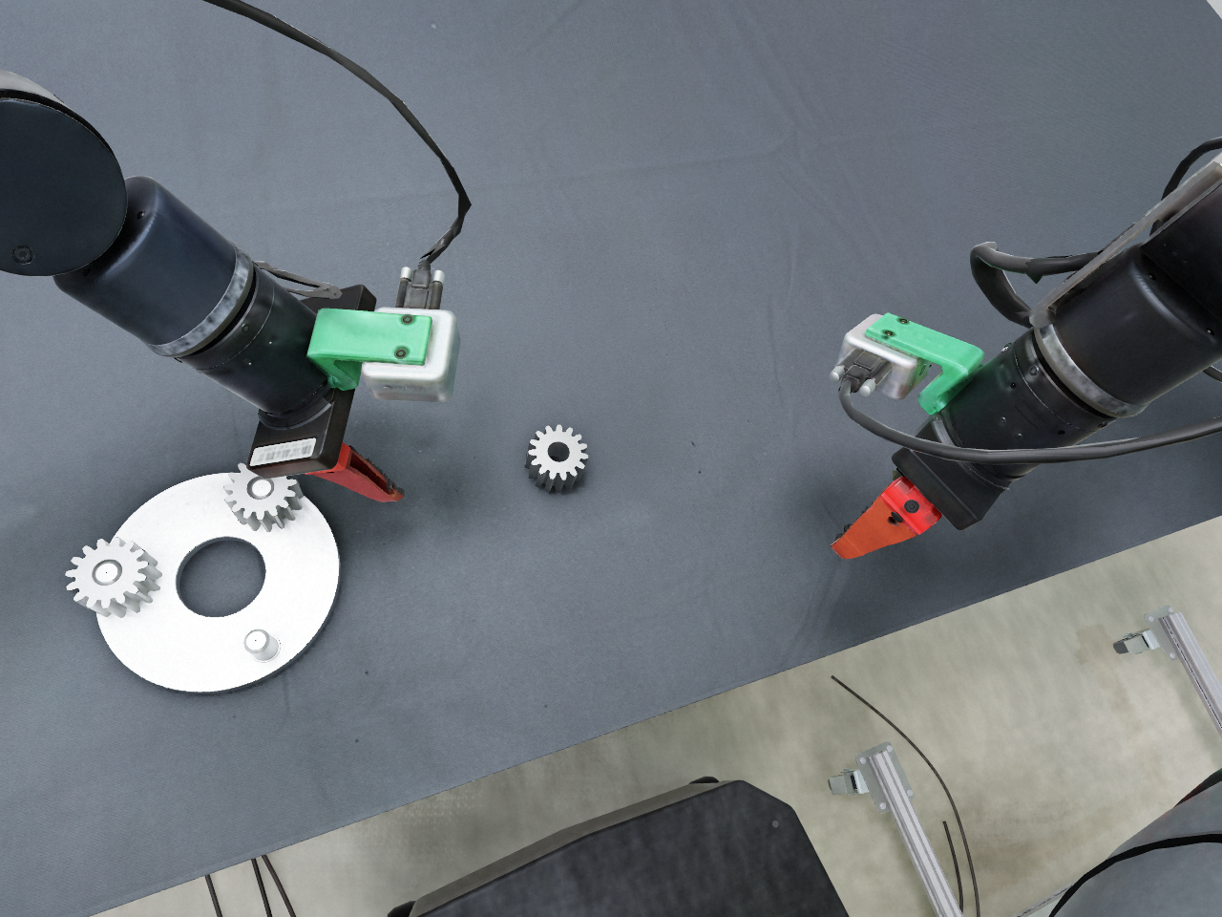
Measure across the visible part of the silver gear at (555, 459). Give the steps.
Actual span ≈ 4.3 cm
Endpoints: (546, 491), (564, 432)
Apparent span = √((564 − 546)² + (491 − 432)²) = 62 px
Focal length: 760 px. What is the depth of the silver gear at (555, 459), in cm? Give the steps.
Depth = focal length × actual span ÷ apparent span = 760 × 4.3 ÷ 62 = 52.7 cm
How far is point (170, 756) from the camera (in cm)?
43.4
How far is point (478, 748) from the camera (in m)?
0.468
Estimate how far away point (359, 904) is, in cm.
117.6
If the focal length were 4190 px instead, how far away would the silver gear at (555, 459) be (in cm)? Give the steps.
Depth = focal length × actual span ÷ apparent span = 4190 × 4.3 ÷ 62 = 290.6 cm
